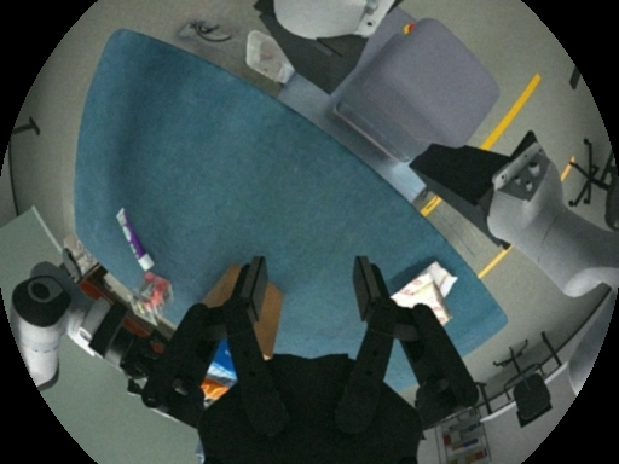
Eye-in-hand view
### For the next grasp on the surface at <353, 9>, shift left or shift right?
Right.

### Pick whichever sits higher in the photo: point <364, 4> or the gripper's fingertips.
Point <364, 4>.

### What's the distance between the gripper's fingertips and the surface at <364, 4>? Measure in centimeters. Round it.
~29 cm.

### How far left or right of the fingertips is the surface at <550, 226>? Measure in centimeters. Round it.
Right by 35 cm.

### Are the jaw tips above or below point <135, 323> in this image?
Above.

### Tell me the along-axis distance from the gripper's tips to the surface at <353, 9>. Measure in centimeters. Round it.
~16 cm.

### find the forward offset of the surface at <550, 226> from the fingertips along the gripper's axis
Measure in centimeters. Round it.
~4 cm.

